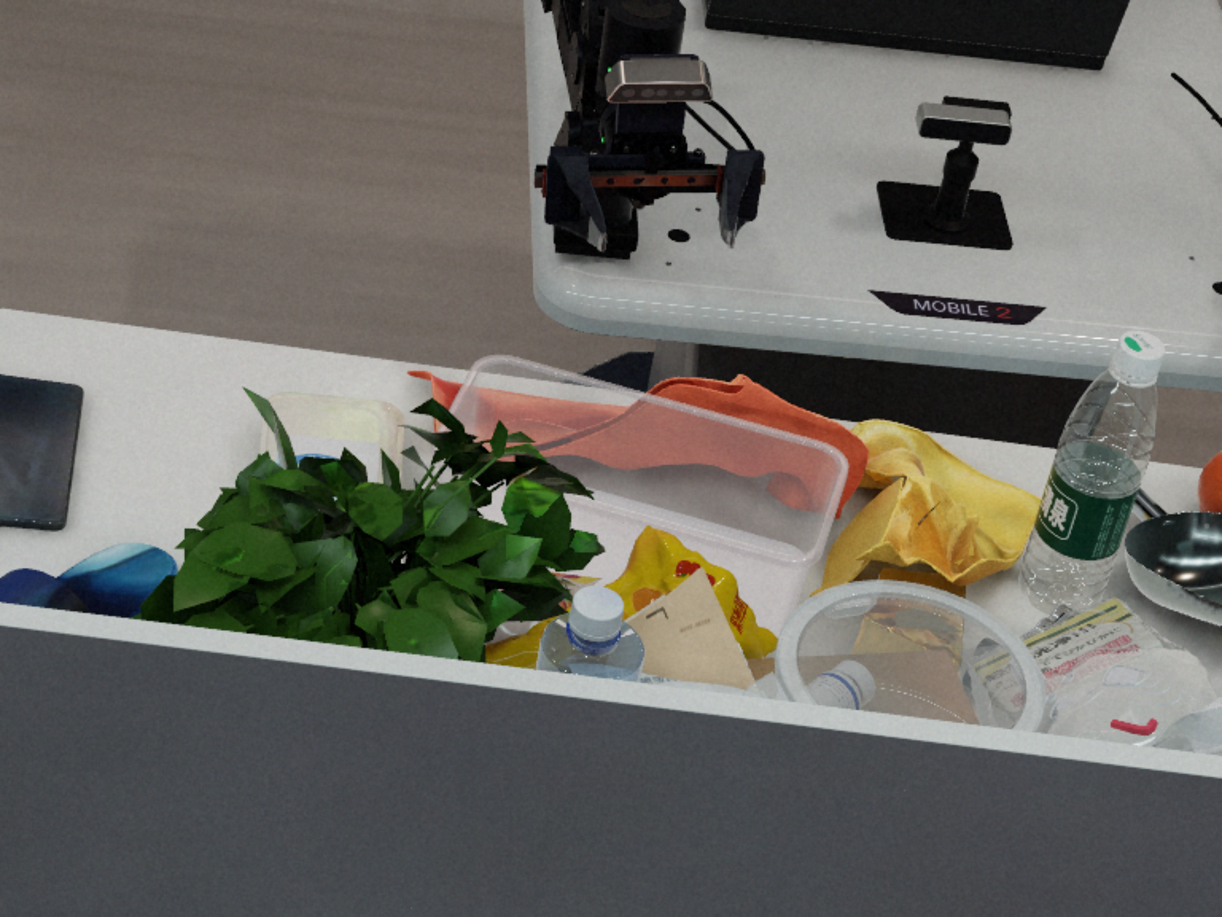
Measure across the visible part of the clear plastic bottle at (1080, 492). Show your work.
Actual span ≈ 6.1 cm
Edge pixels: (1047, 481), (1131, 509)
Apparent span = √((1131 - 1047)² + (509 - 481)²) = 89 px
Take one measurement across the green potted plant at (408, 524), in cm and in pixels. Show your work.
Actual span ≈ 23.2 cm
Edge pixels: (216, 500), (604, 549)
Apparent span = √((604 - 216)² + (549 - 500)²) = 391 px
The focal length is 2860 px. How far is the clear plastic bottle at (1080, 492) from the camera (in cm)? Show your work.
Depth = focal length × actual span / apparent span = 2860 × 6.1 / 89 = 196.0 cm
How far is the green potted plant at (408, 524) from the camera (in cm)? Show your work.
Depth = focal length × actual span / apparent span = 2860 × 23.2 / 391 = 169.7 cm
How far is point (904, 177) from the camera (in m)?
2.488
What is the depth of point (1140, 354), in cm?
191.0
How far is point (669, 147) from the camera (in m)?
2.106
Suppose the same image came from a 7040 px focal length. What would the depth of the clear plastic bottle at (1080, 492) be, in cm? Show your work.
Depth = focal length × actual span / apparent span = 7040 × 6.1 / 89 = 482.5 cm
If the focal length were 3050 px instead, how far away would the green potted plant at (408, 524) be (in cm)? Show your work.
Depth = focal length × actual span / apparent span = 3050 × 23.2 / 391 = 181.0 cm
